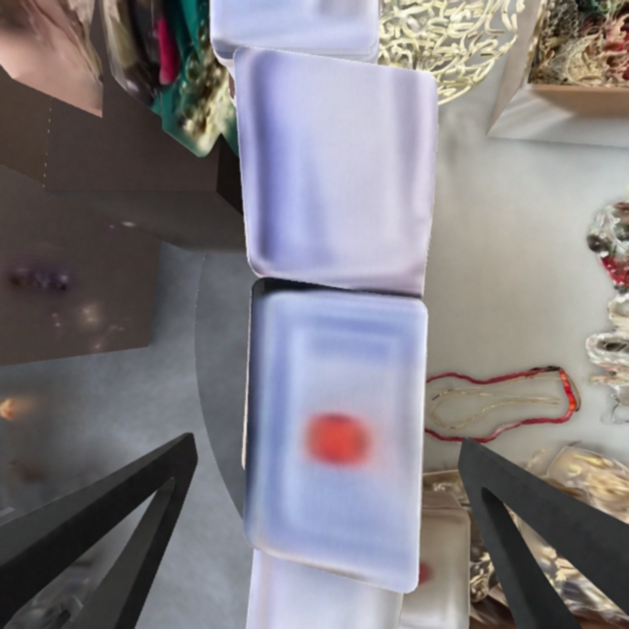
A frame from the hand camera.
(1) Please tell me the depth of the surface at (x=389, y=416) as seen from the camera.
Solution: 4 inches
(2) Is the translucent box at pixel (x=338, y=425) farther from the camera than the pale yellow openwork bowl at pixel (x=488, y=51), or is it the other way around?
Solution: the pale yellow openwork bowl
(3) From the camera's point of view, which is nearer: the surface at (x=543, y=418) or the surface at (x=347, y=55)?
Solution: the surface at (x=347, y=55)
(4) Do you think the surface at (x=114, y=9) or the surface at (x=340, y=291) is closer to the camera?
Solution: the surface at (x=340, y=291)
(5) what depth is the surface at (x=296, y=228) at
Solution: 4 inches
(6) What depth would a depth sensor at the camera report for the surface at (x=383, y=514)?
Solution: 4 inches
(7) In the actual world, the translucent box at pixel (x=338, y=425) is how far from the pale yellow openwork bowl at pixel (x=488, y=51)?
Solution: 16 inches
